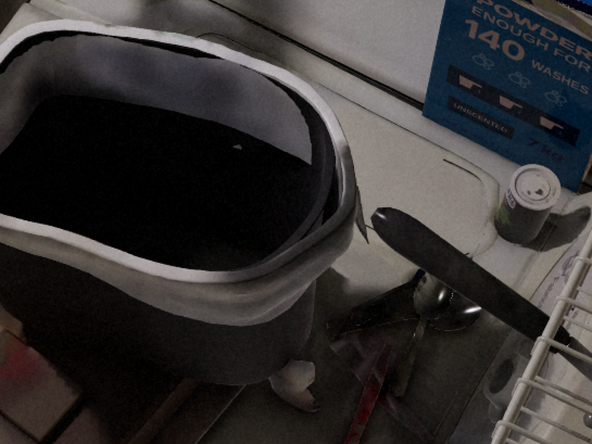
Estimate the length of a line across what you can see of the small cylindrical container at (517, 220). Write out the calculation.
Actual size ~ 4.2 cm
Edges: (504, 193), (548, 215)
Size in pixels = sqrt((548 - 504)**2 + (215 - 193)**2) = 49 px
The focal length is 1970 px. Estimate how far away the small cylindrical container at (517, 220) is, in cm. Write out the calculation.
Depth = focal length * actual size / size in pixels = 1970 * 4.2 / 49 = 168.9 cm
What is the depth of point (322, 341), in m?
1.706
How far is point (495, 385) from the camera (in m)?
1.583
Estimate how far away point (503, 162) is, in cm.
179.8
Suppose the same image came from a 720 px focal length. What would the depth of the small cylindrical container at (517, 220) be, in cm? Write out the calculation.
Depth = focal length * actual size / size in pixels = 720 * 4.2 / 49 = 61.7 cm
